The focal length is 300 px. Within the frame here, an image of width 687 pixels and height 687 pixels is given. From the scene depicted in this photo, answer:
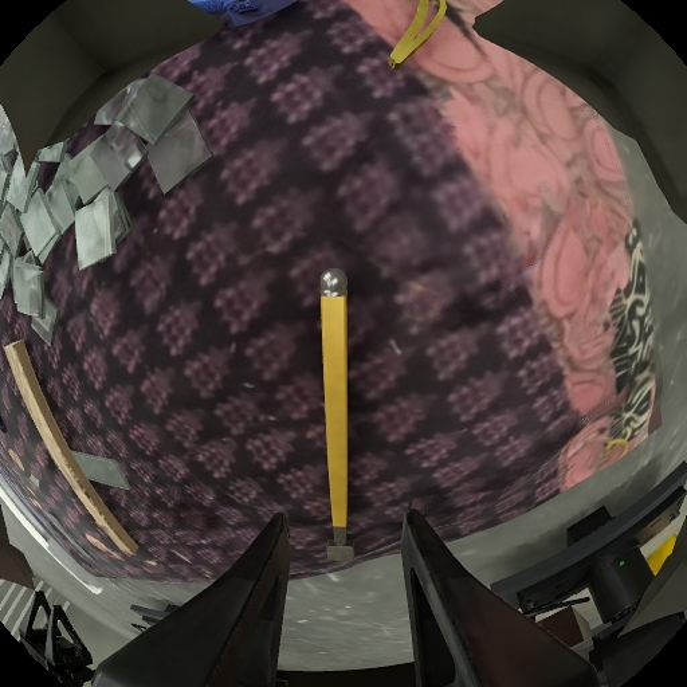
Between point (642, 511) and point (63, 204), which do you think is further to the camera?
point (642, 511)

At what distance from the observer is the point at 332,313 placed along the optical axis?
0.109m

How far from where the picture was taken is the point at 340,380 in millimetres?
117

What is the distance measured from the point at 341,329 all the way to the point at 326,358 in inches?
0.51

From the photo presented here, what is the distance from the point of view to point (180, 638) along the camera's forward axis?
0.030 m

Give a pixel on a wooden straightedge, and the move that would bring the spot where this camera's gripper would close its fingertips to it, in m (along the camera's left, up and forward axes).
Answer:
[44,423], offset (0.215, 0.002, 0.049)

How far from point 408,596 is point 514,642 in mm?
50

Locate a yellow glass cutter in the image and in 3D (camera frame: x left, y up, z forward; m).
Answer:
[337, 294], at (0.002, 0.017, 0.106)

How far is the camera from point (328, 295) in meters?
0.106

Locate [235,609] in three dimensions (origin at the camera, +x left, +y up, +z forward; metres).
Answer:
(0.021, -0.053, 0.041)

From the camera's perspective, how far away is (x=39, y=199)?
88mm

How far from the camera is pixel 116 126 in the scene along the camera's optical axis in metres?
0.084

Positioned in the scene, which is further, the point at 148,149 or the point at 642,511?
the point at 642,511

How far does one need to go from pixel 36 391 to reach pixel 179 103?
206 millimetres

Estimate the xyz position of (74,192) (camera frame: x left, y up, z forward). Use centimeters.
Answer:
(13.7, 7.7, 9.8)

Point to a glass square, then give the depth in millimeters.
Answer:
(90, 172), 93 millimeters

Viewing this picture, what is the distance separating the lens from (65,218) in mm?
100

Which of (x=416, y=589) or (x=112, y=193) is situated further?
(x=112, y=193)

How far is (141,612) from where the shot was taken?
11.92 inches
